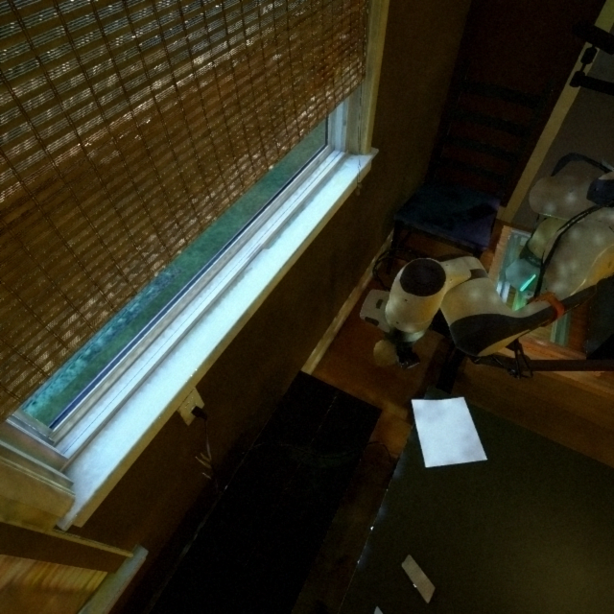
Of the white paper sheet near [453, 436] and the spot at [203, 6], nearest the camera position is the spot at [203, 6].
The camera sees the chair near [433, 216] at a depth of 2.099 m.
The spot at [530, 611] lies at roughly 0.896 m from the camera.
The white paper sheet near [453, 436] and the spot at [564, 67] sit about 1.984 m from each other.
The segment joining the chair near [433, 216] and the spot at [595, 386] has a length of 1.174 m.
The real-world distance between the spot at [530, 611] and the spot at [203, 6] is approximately 1.370 m.
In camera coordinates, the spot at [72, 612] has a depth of 1.034 m.
